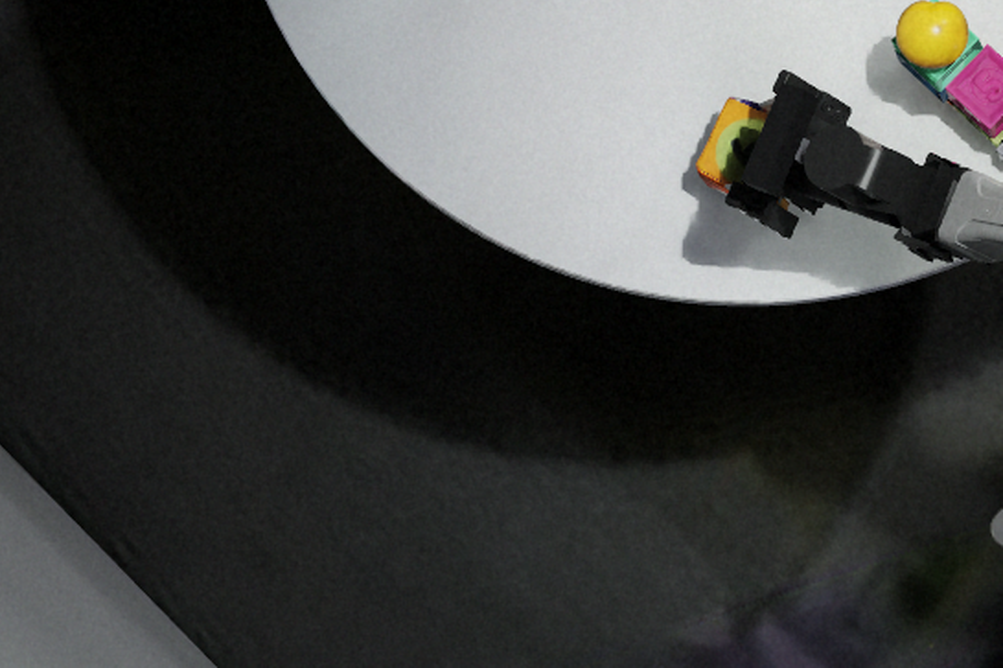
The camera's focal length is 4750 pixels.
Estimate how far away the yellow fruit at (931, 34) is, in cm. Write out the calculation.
Physical size ~ 6.2 cm
Endpoints: (896, 34), (969, 34)
Apparent size = 969 - 896 = 73 px
Depth = focal length * physical size / apparent size = 4750 * 6.2 / 73 = 403.4 cm
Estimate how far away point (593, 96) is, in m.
4.29
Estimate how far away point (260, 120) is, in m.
5.10
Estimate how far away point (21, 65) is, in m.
5.16
